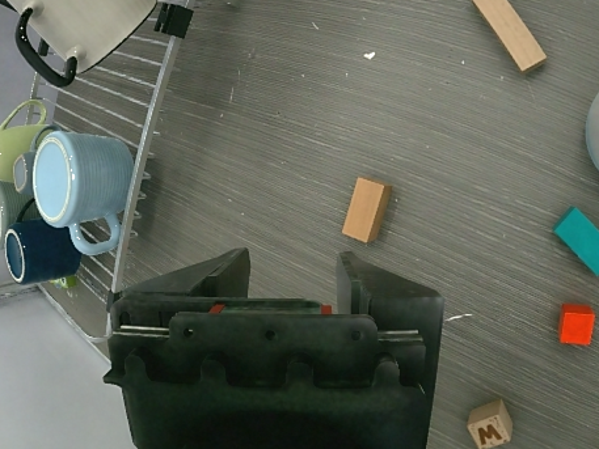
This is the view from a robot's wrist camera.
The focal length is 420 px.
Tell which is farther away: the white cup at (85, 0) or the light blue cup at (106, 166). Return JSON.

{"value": "light blue cup"}

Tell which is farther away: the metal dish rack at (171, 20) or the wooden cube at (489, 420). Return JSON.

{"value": "metal dish rack"}

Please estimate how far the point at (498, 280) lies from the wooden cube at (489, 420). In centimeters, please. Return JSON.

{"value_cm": 11.9}

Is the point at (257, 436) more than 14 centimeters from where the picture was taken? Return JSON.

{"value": false}

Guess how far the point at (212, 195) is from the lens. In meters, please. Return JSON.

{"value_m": 0.454}

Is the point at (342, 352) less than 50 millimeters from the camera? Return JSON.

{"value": false}

